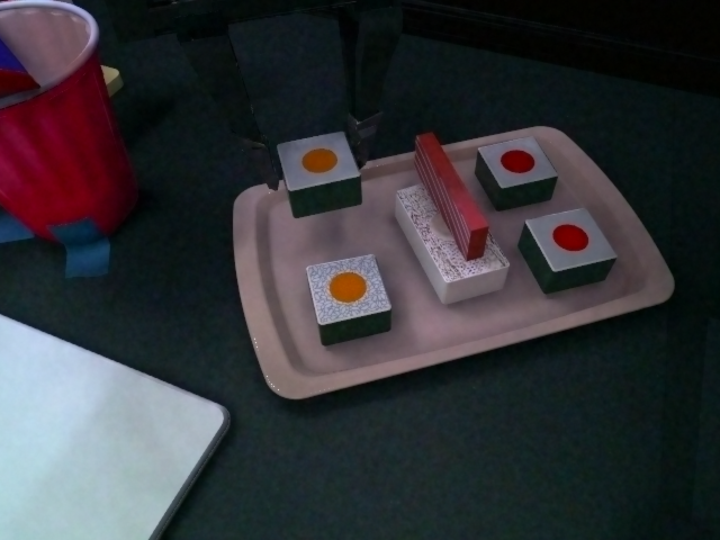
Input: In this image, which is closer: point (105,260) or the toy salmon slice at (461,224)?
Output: toy salmon slice at (461,224)
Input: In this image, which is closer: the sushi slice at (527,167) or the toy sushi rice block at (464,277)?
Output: toy sushi rice block
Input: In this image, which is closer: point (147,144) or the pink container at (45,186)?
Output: pink container at (45,186)
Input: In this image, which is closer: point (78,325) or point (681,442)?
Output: point (681,442)
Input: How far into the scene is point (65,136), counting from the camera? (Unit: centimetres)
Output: 28.4
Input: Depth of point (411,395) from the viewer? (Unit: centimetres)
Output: 28.6
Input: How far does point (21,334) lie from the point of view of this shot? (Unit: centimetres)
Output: 30.7
